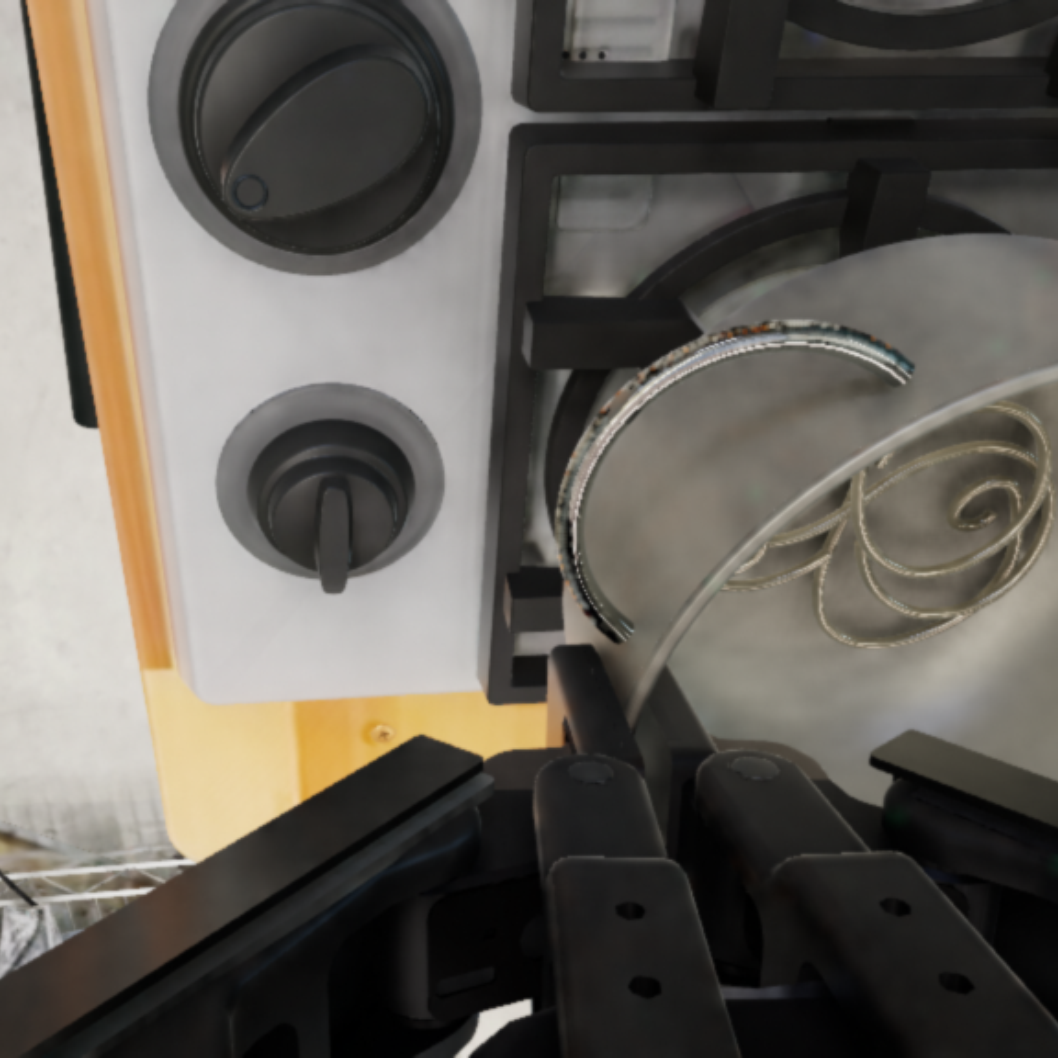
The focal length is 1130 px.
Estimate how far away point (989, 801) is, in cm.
10.9
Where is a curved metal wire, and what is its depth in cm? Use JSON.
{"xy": [855, 507], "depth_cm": 19.1}
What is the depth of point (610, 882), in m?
0.09
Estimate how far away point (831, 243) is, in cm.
22.8
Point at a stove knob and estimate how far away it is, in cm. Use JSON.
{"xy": [351, 506], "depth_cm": 23.3}
